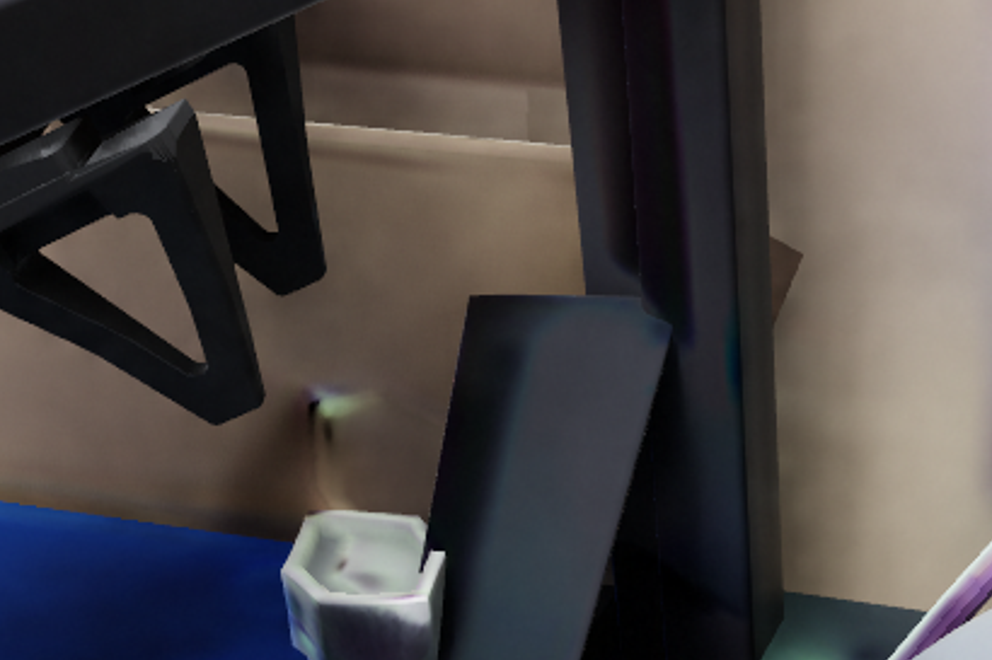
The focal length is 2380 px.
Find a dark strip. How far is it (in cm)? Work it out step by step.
Position in the image: (540, 441)
Edges: (426, 538), (607, 570)
Size in pixels = √((607 - 426)² + (570 - 538)²) = 184 px
Physical size ≈ 4.7 cm
Depth = focal length · physical size / size in pixels = 2380 · 4.7 / 184 = 60.8 cm
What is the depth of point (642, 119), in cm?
56.9
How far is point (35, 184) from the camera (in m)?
0.503
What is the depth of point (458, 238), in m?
0.644
